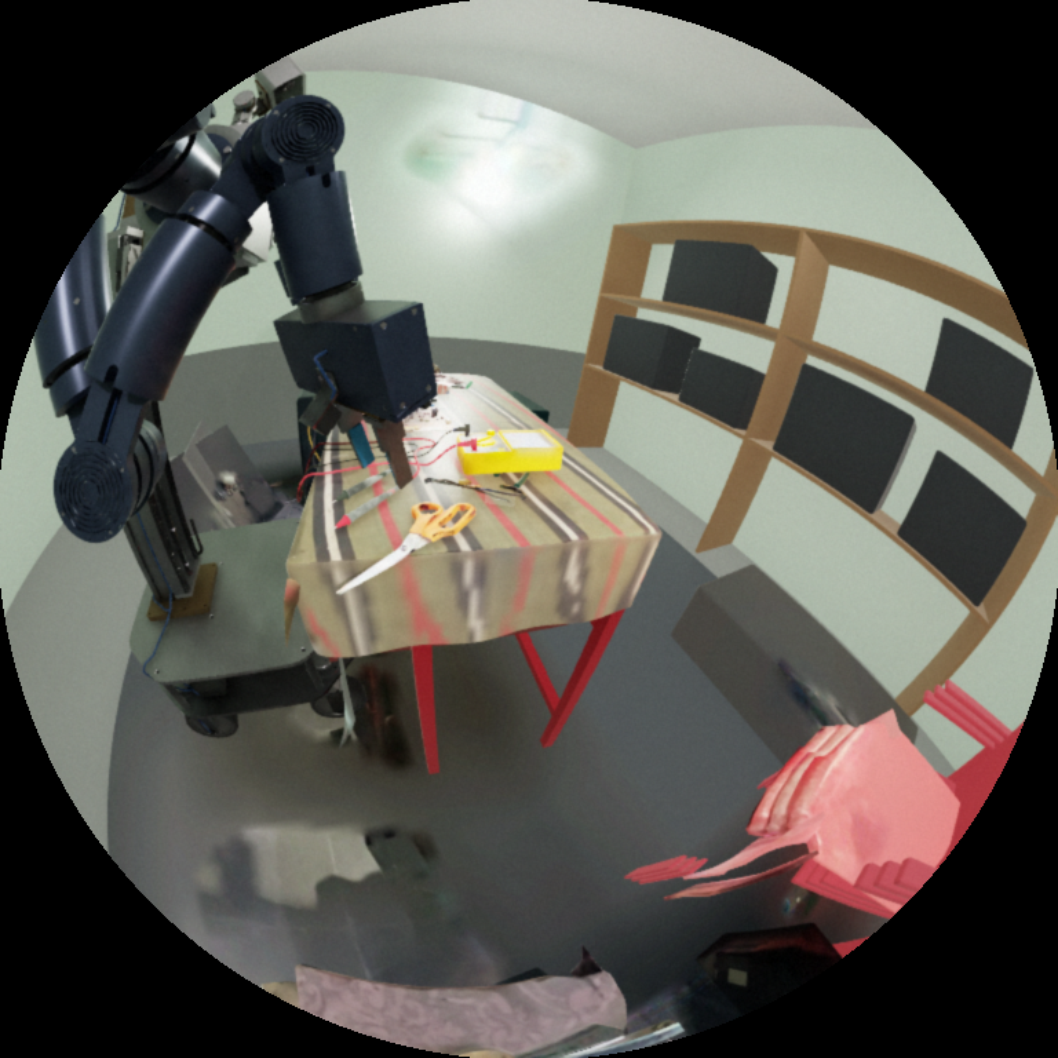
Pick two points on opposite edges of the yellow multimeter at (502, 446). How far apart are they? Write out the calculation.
True span ≈ 16.2 cm
Edge pixels: (457, 449), (560, 444)
Span in pixels = √((560 − 457)² + (449 − 444)²) = 103 px
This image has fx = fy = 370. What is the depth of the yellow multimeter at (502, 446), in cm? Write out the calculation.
Distance from the camera = focal length × true span / span in pixels = 370 × 16.2 / 103 = 58.2 cm
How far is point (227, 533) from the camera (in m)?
0.817
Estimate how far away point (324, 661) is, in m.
0.723
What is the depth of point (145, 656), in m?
0.439
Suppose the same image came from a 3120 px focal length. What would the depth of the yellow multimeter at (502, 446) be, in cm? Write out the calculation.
Distance from the camera = focal length × true span / span in pixels = 3120 × 16.2 / 103 = 490.7 cm
